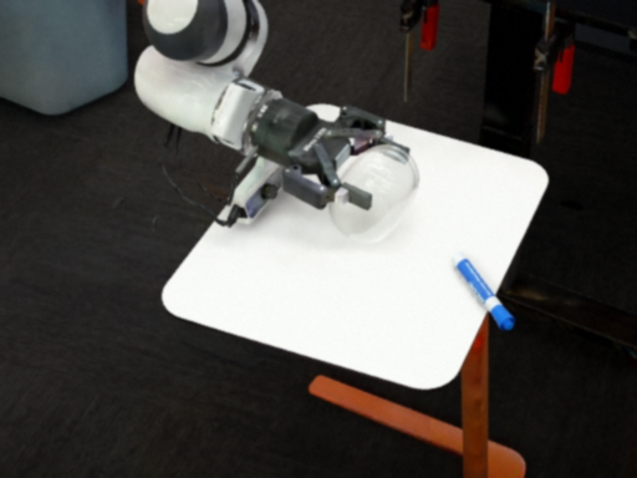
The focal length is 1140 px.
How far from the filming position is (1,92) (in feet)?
8.587

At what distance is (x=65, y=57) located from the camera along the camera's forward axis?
2.503m

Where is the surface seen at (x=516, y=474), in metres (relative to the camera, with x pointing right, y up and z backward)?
(0.322, -0.383, -1.842)

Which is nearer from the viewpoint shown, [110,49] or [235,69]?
[235,69]

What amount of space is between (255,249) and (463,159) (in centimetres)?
30.3

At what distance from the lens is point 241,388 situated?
200.6 centimetres

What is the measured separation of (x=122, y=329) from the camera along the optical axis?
2.119m

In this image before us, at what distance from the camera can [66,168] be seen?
8.065 feet

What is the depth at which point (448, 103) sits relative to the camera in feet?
8.403

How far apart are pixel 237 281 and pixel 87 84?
1383 mm

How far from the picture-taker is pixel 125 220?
2.331 m

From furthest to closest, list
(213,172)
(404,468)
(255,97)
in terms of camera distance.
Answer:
(213,172), (404,468), (255,97)

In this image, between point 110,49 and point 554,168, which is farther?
point 110,49

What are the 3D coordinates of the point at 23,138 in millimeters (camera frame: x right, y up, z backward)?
(-661, 224, -2539)

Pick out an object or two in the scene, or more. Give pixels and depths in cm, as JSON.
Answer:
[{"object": "clear glass", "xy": [388, 192], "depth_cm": 126.7}, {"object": "blue marker", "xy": [475, 286], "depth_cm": 128.4}]

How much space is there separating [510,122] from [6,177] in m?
1.187

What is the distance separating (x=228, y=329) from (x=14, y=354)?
941mm

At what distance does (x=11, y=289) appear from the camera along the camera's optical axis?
2.206m
